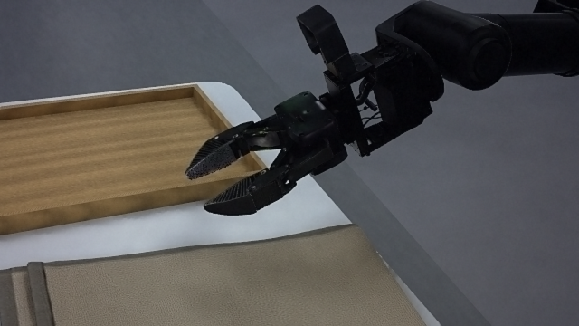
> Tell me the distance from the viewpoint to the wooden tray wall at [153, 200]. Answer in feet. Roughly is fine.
The camera is 3ft from the wooden tray wall at [153, 200].
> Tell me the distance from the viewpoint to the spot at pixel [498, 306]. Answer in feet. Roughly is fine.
The camera is 7ft from the spot at pixel [498, 306].
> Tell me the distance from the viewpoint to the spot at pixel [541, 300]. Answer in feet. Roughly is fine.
The camera is 7ft from the spot at pixel [541, 300].
